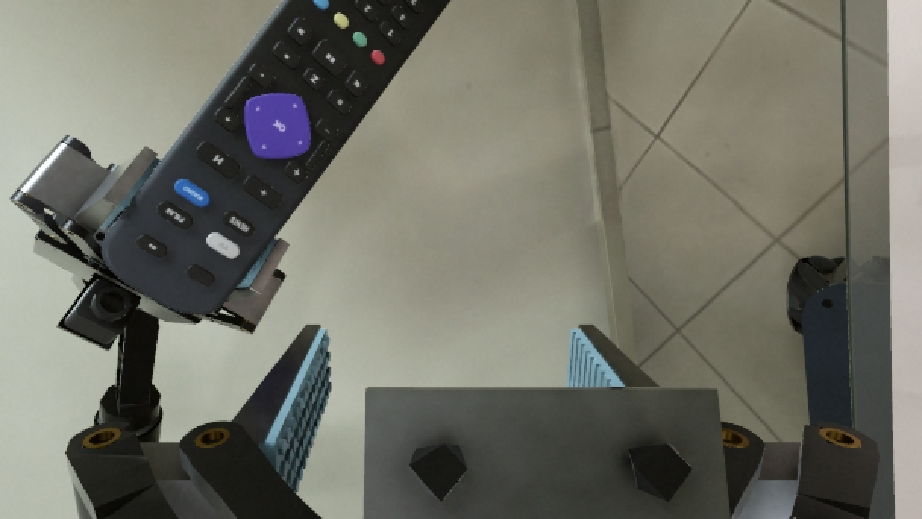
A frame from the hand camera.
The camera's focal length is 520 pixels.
> gripper pushed 68 millimetres where it points... still short of the black remote control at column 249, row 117?
no
> what correction lines the end effector up with the black remote control? horizontal and vertical
Use mm.
71 millimetres to the left, then 75 millimetres up
> left/right distance from the fingertips to the surface at column 225, row 242
Use mm.
81 millimetres to the left
> Teleop check — nudging the hand 40 millimetres forward, would it still be short of the surface at column 225, row 242?
no
